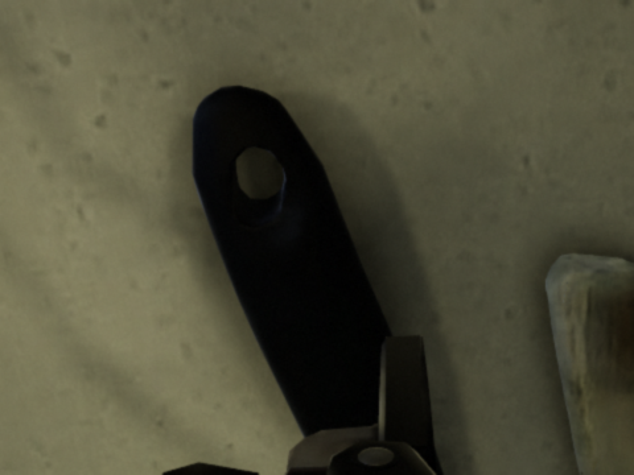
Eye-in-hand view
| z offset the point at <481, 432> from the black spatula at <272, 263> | 4 centimetres |
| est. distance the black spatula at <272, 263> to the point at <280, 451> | 6 centimetres |
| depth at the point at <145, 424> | 24 centimetres |
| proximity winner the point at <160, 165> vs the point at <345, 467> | The point at <345, 467> |
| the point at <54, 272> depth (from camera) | 23 centimetres |
